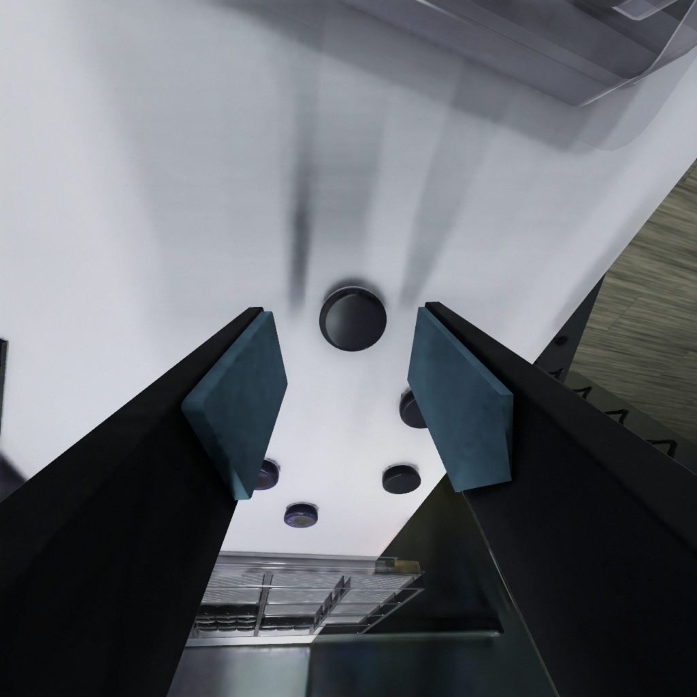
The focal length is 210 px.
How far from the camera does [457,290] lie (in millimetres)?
101

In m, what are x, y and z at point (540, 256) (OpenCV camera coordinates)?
(0.086, -0.041, 0.095)

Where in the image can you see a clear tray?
(384, 584)

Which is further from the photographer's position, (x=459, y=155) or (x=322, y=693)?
(x=322, y=693)

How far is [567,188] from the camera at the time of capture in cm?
8.2

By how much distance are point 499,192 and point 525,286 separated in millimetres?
45

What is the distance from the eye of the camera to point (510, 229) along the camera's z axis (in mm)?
89

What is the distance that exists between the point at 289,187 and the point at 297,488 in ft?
0.697

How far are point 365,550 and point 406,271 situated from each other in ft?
1.102

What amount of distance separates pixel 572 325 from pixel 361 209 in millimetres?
753

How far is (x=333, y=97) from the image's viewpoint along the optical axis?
6.8 cm

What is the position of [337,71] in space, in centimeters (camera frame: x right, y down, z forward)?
(-0.3, -8.5, 6.5)

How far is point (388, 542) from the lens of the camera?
0.836 ft

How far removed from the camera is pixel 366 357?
11.9cm

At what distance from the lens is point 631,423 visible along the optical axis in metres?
0.842

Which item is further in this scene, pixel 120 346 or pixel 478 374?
pixel 120 346

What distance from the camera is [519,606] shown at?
0.032m

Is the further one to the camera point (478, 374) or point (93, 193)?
point (93, 193)
